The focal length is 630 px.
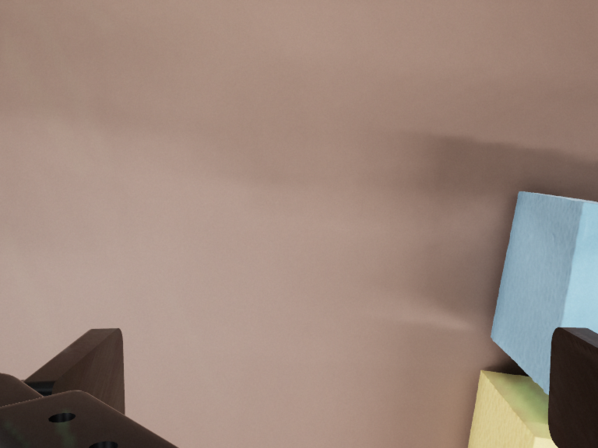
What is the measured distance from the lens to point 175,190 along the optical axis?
243mm

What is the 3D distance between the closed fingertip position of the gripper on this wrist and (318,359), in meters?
0.113

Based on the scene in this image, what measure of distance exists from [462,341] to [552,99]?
0.099m

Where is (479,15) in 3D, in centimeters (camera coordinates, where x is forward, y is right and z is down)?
(23.5, 6.8, -7.8)

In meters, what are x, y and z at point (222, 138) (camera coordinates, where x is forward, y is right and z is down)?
(0.241, -0.029, -0.033)

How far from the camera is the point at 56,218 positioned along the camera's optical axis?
244 mm

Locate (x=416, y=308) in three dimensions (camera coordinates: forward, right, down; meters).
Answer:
(0.247, 0.046, 0.033)

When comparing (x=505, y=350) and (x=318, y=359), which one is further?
(x=318, y=359)

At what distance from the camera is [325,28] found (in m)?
0.236

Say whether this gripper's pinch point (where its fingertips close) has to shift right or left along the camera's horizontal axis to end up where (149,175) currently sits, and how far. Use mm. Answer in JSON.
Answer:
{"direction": "left", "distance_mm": 64}

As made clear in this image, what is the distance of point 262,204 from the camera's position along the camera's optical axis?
243mm

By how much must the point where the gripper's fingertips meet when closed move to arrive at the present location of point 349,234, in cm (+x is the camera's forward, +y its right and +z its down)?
(10.5, 1.3, -2.5)

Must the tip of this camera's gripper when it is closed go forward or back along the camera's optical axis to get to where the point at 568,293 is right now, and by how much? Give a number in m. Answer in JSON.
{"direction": "forward", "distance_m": 0.047}

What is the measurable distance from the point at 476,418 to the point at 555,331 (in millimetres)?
135

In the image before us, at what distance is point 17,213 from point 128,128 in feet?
0.181

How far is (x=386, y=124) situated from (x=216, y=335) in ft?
0.348

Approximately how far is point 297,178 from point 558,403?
141 millimetres

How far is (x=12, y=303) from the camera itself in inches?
9.76

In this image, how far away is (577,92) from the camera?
23.8 centimetres

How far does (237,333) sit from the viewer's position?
0.816 ft

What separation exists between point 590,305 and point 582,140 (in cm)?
8.1

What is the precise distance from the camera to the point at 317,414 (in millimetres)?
252

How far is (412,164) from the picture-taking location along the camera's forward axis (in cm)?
24.1
